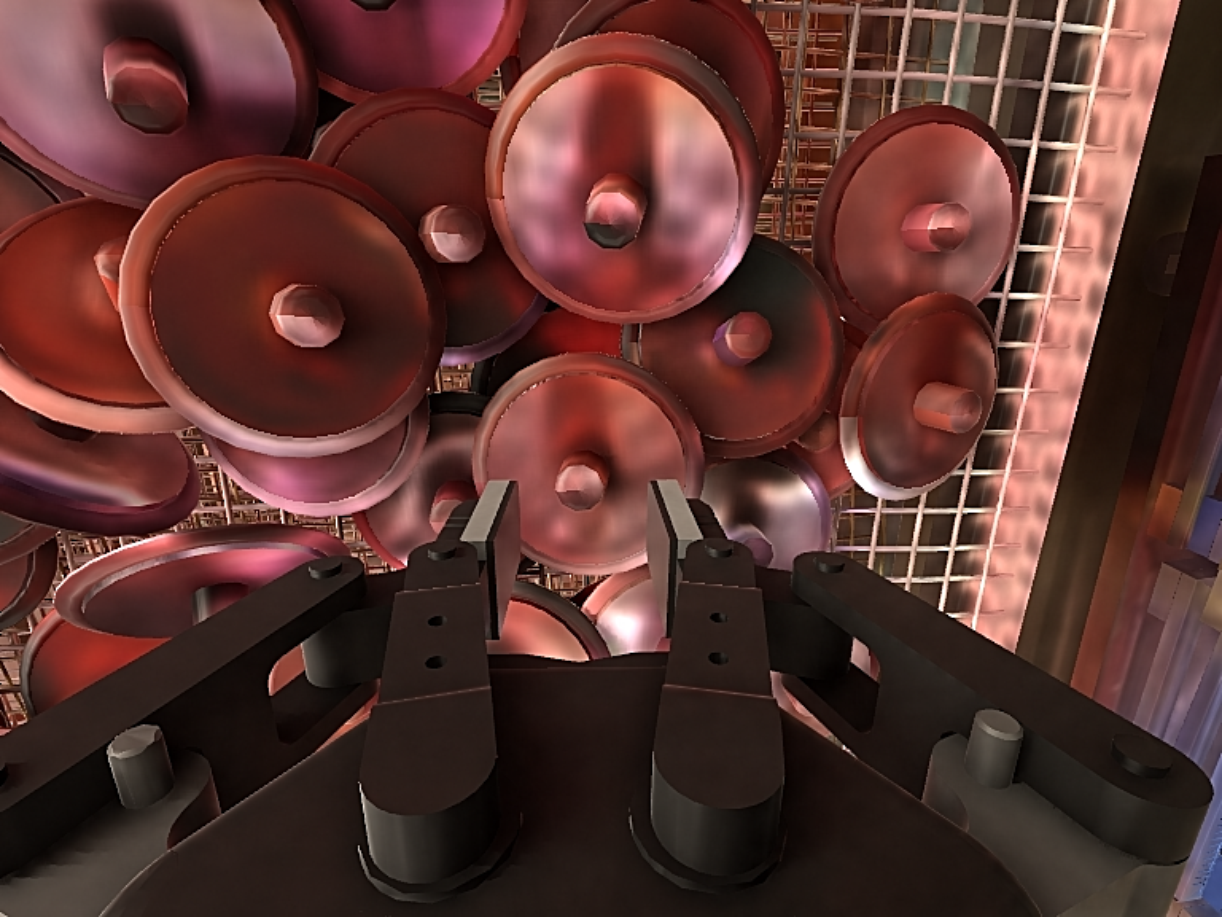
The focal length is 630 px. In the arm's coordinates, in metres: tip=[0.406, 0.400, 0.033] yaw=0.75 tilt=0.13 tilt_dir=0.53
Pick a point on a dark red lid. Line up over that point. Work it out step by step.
Dark red lid: pixel (295, 363)
Spot straight below the gripper: (574, 491)
Error right in the picture ≈ -0.067 m
Error up in the picture ≈ 0.037 m
Picture right, in the arm's axes = (cos(yaw), sin(yaw)) = (cos(0.75), sin(0.75)) = (0.732, 0.682)
Picture up, in the arm's axes = (-sin(yaw), cos(yaw)) = (-0.682, 0.732)
Move = error right × picture right + error up × picture up = -0.067 × (0.732, 0.682) + 0.037 × (-0.682, 0.732) = (-0.074, -0.019) m
Goal = tip + move = (0.406, 0.400) + (-0.074, -0.019) = (0.332, 0.381) m
Distance to move = √((-0.074)² + (-0.019)²) = 0.076 m
Lined up before the move (within 0.02 m)? 0.076 ≥ 0.02, so no
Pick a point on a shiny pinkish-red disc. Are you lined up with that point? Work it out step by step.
Shiny pinkish-red disc: pixel (657, 174)
Spot straight below the gripper: (574, 491)
Error right in the picture ≈ 0.022 m
Error up in the picture ≈ 0.081 m
Picture right, in the arm's axes = (cos(yaw), sin(yaw)) = (cos(0.75), sin(0.75)) = (0.732, 0.682)
Picture up, in the arm's axes = (-sin(yaw), cos(yaw)) = (-0.682, 0.732)
Move = error right × picture right + error up × picture up = 0.022 × (0.732, 0.682) + 0.081 × (-0.682, 0.732) = (-0.039, 0.074) m
Goal = tip + move = (0.406, 0.400) + (-0.039, 0.074) = (0.367, 0.474) m
Distance to move = √((-0.039)² + 0.074²) = 0.084 m
Lined up (within 0.02 m)? 0.084 ≥ 0.02, so no
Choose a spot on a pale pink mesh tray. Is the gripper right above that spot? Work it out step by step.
Pale pink mesh tray: pixel (1057, 137)
Spot straight below the gripper: (574, 491)
Error right in the picture ≈ 0.163 m
Error up in the picture ≈ 0.097 m
Picture right, in the arm's axes = (cos(yaw), sin(yaw)) = (cos(0.75), sin(0.75)) = (0.732, 0.682)
Picture up, in the arm's axes = (-sin(yaw), cos(yaw)) = (-0.682, 0.732)
Move = error right × picture right + error up × picture up = 0.163 × (0.732, 0.682) + 0.097 × (-0.682, 0.732) = (0.053, 0.182) m
Goal = tip + move = (0.406, 0.400) + (0.053, 0.182) = (0.459, 0.582) m
Distance to move = √(0.053² + 0.182²) = 0.190 m
Lined up (within 0.02 m)? 0.190 ≥ 0.02, so no
